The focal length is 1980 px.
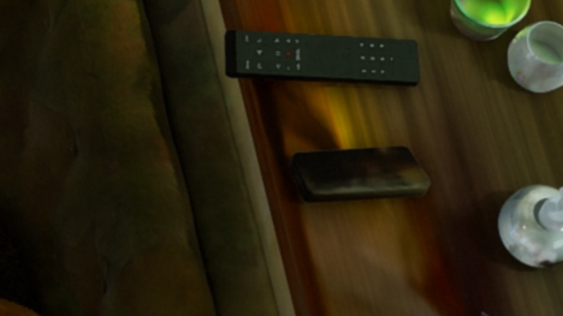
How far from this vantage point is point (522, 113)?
182.4 cm

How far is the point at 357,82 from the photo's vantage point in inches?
70.47

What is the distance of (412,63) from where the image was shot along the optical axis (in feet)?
5.914

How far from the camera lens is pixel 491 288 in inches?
68.62

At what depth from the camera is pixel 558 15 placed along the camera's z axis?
1.876 metres

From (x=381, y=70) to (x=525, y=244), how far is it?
20.7 cm

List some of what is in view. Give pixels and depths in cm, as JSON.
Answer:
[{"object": "black block", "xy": [383, 182], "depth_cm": 174.0}, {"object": "remote", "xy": [390, 67], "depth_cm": 179.7}, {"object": "clear glass", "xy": [532, 54], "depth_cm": 179.7}]

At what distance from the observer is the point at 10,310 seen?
211.2 cm

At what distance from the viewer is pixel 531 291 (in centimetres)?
174.9

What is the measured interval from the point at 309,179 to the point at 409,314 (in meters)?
0.145

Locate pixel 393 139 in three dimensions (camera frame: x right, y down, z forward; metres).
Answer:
(0.102, -0.016, 1.789)

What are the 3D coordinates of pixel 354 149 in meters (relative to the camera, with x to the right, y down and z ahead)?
(0.064, -0.007, 1.749)

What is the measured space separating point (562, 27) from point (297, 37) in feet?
0.804

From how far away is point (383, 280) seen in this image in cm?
172.8
